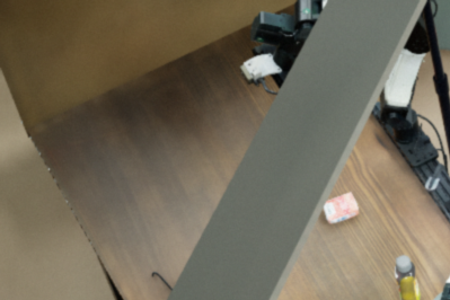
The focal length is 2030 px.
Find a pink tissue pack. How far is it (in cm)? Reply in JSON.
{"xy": [345, 209], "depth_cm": 471.8}
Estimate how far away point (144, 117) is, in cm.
500.8
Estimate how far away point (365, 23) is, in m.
2.461
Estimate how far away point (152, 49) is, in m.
5.039
